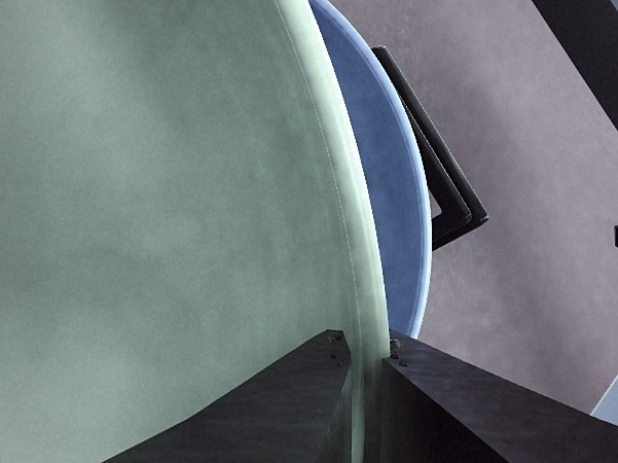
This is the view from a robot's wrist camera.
Input: Camera-to-point at (246, 25) range? A rough figure will do.
Output: approx. 9cm
Input: What's the distance from my viewpoint to the point at (103, 421)? A rough figure will do.
Output: approx. 13cm
Input: I'm wondering how far the point at (354, 19) is from the point at (246, 25). A rough figure will do.
Output: approx. 43cm
Input: Depth reading at the point at (113, 347)? A rough figure will do.
Output: approx. 12cm
Input: What's the spatial distance between the point at (526, 340) and the point at (103, 421)? A rough figure will do.
Output: approx. 39cm
Input: Checking: how far is the point at (155, 226) from my camera right now? A rough figure will do.
Output: approx. 11cm
Input: Looking at this photo, what's the depth of the point at (40, 16)? A rough figure will do.
Output: approx. 11cm
Input: Estimate how far from the lens the point at (526, 340) is. A rough figure will do.
Output: approx. 47cm
